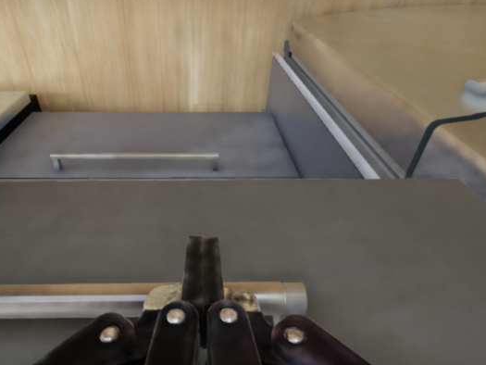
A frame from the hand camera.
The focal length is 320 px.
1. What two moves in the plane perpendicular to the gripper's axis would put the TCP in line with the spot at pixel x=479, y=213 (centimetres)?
Right by 19.2 cm, down by 2.4 cm
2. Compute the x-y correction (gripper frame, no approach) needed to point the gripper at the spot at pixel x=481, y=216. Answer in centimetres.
Right by 19.2 cm, down by 2.5 cm
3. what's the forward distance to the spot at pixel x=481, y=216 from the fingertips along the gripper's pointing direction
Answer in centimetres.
7.5 cm
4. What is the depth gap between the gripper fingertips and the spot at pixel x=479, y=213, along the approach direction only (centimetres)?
7.7 cm
